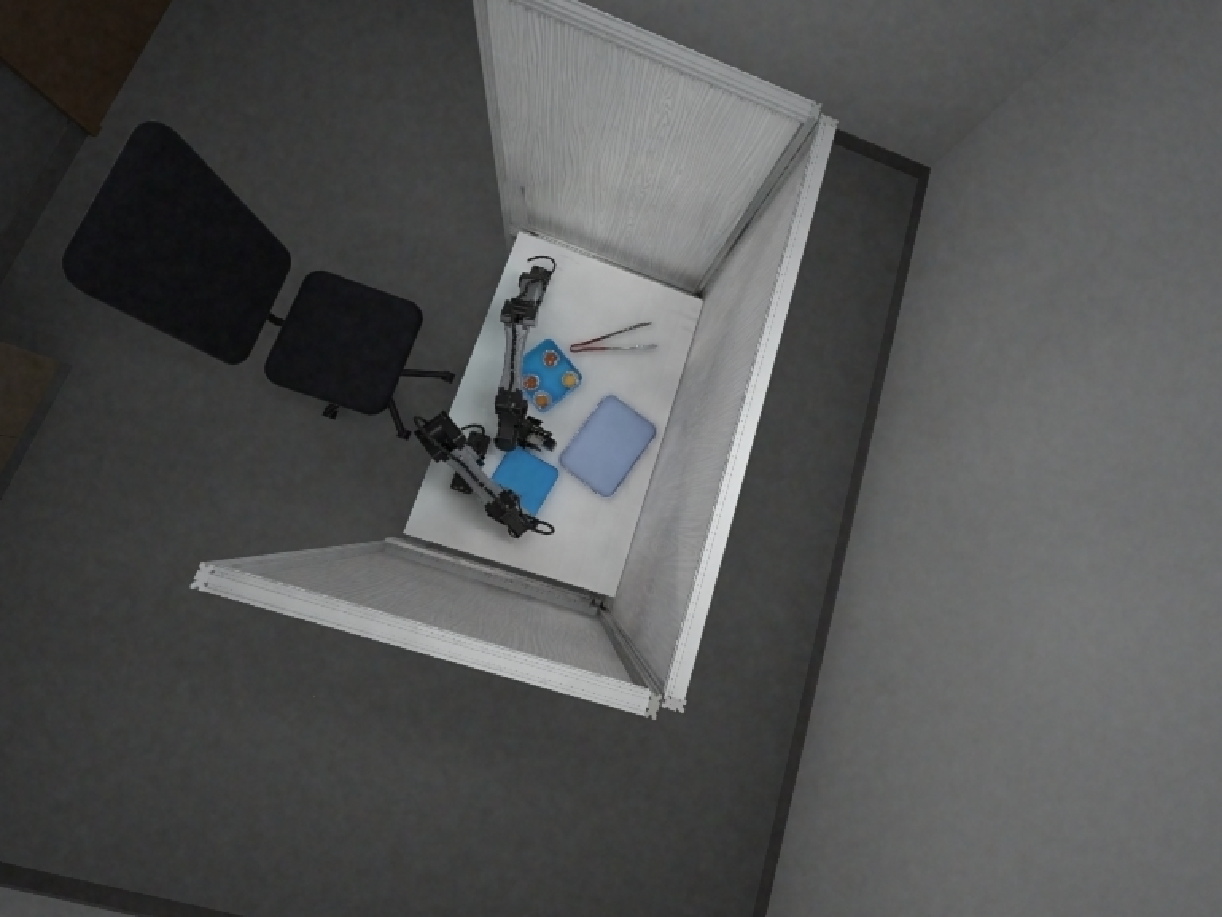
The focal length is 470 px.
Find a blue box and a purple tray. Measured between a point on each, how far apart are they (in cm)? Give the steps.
Blue box: pixel (544, 376), depth ≈ 161.2 cm
Purple tray: pixel (611, 457), depth ≈ 160.8 cm
Gap across the image ≈ 35.9 cm
Depth gap = 161.2 − 160.8 = 0.4 cm
Straight-line distance = √(gap across the image² + depth gap²) = √(35.9² + 0.4²) = 35.9 cm
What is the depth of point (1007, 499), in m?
1.635
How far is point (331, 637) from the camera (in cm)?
208.5
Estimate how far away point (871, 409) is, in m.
2.554
